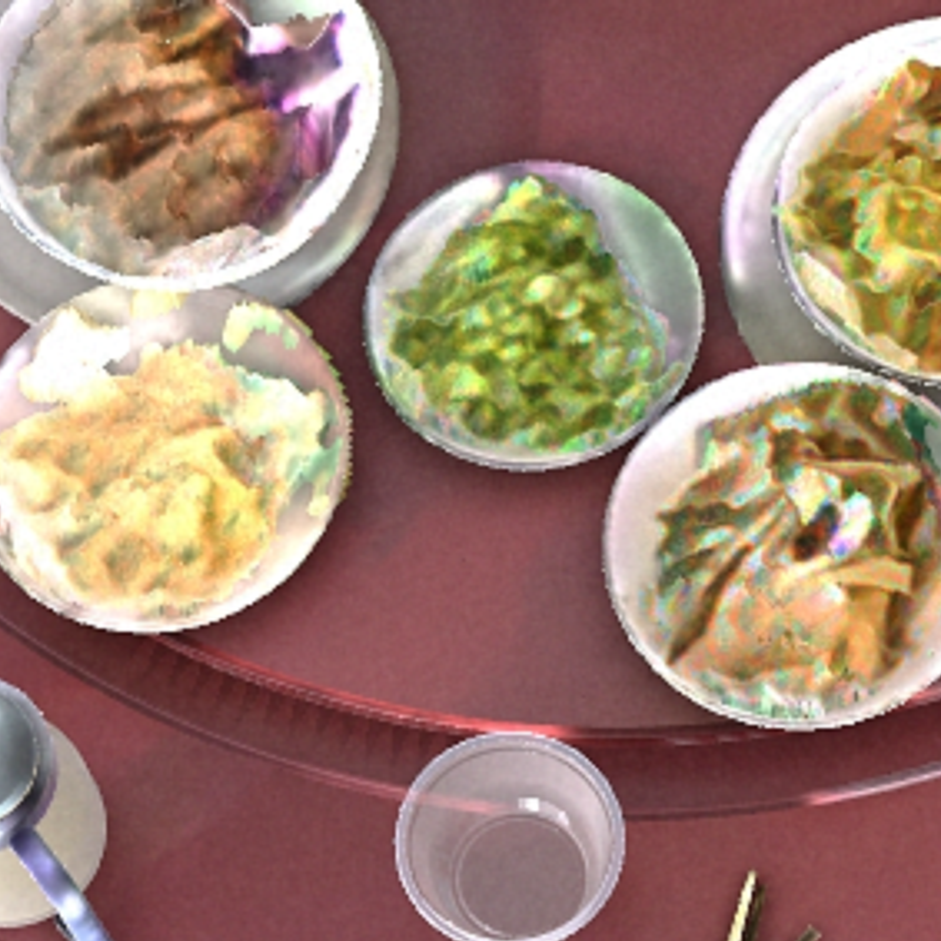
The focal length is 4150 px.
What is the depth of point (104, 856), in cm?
224.0
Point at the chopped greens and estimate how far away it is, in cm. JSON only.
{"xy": [537, 304], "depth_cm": 224.6}
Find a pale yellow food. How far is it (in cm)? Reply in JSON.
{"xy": [214, 523], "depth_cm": 224.6}
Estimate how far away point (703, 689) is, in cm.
216.0
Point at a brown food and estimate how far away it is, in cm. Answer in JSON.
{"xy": [836, 566], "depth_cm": 217.4}
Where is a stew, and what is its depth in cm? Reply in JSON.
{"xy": [194, 111], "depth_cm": 230.2}
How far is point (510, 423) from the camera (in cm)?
223.7
